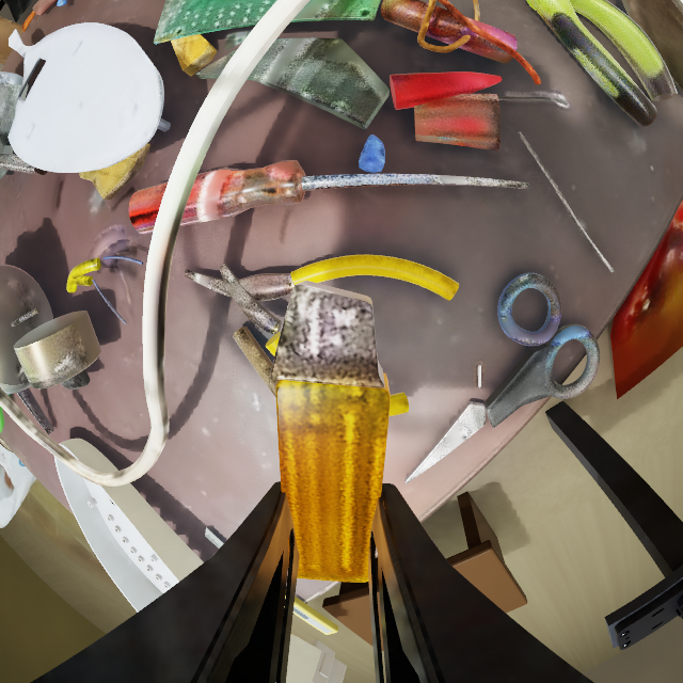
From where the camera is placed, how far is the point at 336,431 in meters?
0.072

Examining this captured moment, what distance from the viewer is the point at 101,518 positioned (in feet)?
0.684

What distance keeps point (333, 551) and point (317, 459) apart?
30mm

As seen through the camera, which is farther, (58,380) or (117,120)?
(58,380)

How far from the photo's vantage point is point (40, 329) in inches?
5.72

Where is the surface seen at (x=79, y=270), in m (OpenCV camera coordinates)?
(-0.132, -0.036, 0.140)

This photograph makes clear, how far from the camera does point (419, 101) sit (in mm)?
115

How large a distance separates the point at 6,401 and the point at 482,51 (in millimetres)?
293

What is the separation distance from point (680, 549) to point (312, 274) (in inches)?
16.98

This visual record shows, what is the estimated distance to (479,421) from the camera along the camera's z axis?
0.502 feet

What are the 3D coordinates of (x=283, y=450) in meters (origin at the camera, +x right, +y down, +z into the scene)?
(-0.013, 0.024, 0.074)

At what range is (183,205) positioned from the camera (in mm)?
95

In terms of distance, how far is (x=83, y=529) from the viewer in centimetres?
19.0

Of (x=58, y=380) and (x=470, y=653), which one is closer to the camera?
(x=470, y=653)

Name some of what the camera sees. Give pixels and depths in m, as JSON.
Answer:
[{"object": "orange rectangular block", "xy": [339, 385], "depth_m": 0.070}, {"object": "green handled pliers", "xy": [582, 50], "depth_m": 0.096}, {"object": "yellow handled cutting pliers", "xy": [256, 287], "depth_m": 0.146}, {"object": "metal motor", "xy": [58, 346], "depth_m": 0.135}, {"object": "long white cable", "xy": [153, 370], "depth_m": 0.115}, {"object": "scissors", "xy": [533, 387], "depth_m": 0.143}]

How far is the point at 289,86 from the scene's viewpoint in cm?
12.9

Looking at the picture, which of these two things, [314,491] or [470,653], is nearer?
[470,653]

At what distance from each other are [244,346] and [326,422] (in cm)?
9.4
